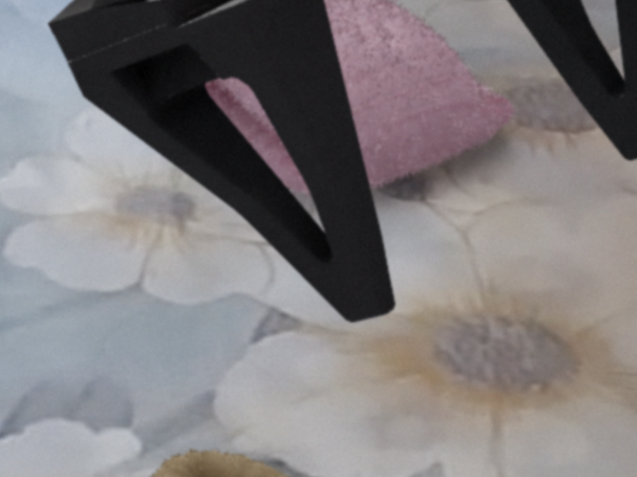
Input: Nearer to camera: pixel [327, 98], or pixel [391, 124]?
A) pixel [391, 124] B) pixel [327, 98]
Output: B
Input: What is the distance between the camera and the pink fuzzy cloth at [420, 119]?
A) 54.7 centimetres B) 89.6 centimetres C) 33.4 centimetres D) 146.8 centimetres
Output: B
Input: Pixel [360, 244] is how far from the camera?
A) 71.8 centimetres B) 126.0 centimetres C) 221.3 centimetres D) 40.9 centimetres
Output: A
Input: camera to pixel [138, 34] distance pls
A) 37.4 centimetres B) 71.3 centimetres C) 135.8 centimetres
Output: B
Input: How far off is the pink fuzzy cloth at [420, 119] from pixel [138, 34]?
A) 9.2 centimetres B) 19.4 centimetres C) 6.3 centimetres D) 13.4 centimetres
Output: B
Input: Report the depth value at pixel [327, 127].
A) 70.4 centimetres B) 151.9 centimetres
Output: A
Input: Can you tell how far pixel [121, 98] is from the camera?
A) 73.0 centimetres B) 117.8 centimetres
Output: A
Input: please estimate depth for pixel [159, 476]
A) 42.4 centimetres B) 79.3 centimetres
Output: B
